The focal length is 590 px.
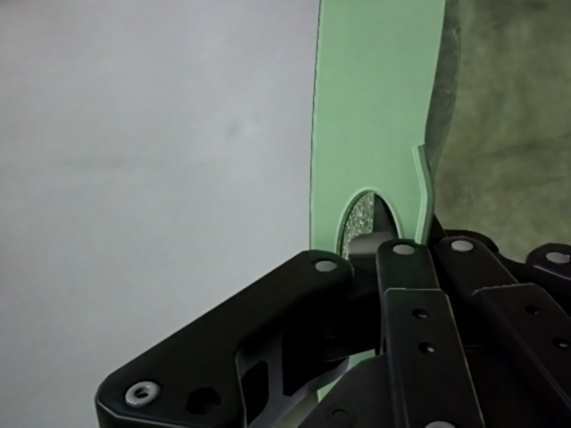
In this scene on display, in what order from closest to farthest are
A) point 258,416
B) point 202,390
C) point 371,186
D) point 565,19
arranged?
1. point 202,390
2. point 258,416
3. point 371,186
4. point 565,19

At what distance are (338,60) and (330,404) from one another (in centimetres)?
7.3

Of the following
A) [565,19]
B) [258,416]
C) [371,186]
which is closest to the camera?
[258,416]

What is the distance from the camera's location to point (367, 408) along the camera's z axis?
8.8 centimetres

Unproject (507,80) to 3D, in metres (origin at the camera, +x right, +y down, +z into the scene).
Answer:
(0.116, -0.070, 0.304)

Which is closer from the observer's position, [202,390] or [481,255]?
[202,390]

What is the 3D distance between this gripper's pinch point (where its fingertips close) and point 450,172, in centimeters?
17.0

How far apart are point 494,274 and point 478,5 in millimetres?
219

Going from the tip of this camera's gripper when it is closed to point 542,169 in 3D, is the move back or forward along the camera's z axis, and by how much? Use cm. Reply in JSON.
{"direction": "forward", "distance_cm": 15.9}

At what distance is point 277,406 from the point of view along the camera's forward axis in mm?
117

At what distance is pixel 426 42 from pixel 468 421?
0.074m

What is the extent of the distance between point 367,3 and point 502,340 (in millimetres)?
72

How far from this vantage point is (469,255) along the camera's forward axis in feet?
0.405

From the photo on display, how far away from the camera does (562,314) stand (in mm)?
97

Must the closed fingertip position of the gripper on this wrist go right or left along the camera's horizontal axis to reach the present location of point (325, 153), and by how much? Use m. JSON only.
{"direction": "left", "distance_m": 0.023}

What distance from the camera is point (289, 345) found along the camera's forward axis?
128mm

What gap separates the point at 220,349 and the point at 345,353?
0.037 meters

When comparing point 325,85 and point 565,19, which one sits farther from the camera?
point 565,19

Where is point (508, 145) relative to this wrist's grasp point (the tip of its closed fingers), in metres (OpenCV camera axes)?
(0.094, -0.038, 0.156)

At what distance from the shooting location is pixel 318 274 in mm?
120

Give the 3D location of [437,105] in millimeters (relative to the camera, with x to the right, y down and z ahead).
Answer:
(81, -58, 311)

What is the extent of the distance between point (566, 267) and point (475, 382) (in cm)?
4.1

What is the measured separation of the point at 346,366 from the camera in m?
0.131

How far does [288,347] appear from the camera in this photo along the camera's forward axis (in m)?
0.128

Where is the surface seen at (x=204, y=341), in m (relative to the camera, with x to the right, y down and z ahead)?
(-0.014, 0.022, 0.102)

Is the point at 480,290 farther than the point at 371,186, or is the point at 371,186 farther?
the point at 371,186

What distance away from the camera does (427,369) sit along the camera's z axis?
8.7 cm
